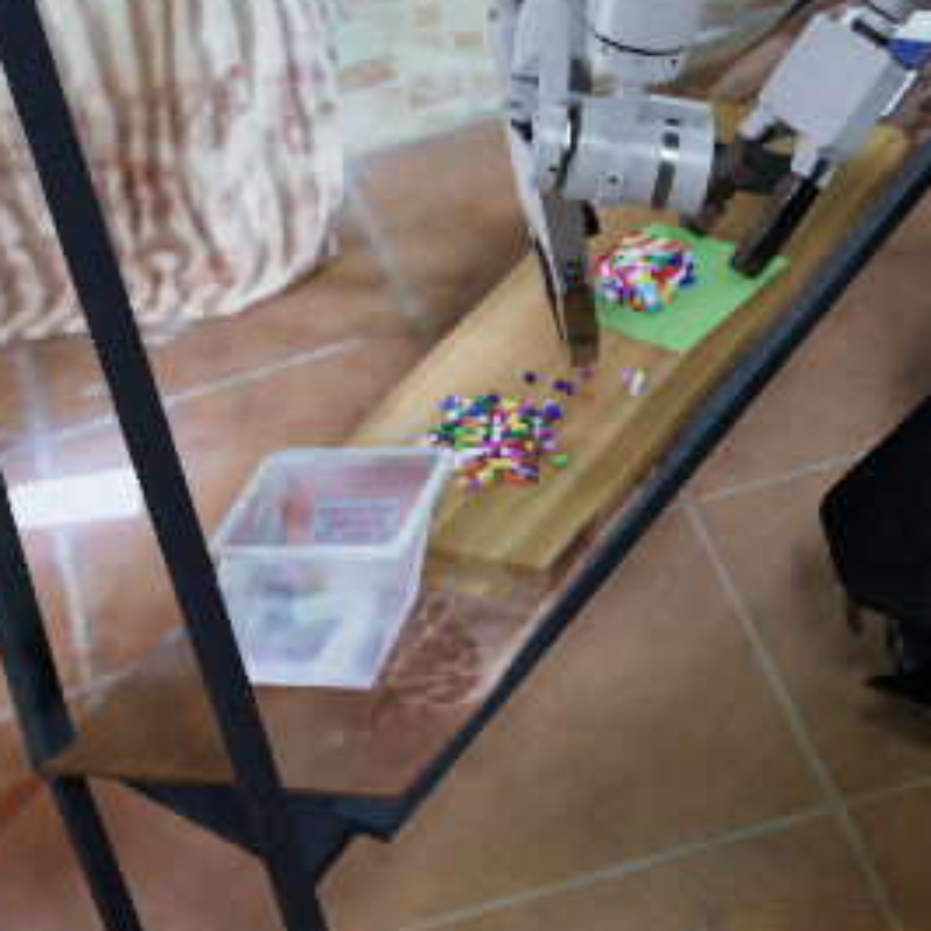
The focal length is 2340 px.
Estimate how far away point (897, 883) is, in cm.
251.1
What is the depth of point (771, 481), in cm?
312.0
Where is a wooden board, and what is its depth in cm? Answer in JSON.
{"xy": [607, 456], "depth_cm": 242.2}
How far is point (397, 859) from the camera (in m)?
2.679
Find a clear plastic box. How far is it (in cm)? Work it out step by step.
Pixel: (348, 603)
Endpoints: (330, 448), (330, 686)
Apparent size = 686 − 448 = 238 px
Actual size ≈ 23.4 cm
Distance = focal length × actual size / apparent size = 2340 × 23.4 / 238 = 230.1 cm
